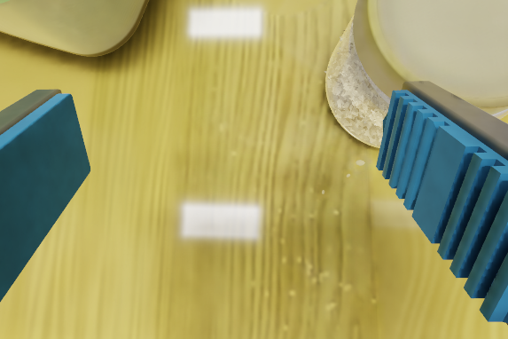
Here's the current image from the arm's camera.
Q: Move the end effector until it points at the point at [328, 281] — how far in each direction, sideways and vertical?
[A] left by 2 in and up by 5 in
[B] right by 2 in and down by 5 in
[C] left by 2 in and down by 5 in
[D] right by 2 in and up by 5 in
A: [B] right by 2 in and down by 5 in
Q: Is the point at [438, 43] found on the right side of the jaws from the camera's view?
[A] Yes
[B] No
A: [A] Yes
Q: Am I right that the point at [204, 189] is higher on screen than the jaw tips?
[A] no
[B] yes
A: [A] no
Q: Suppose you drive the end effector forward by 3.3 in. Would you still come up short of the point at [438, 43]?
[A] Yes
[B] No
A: [B] No
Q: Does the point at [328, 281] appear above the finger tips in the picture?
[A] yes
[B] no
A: [B] no
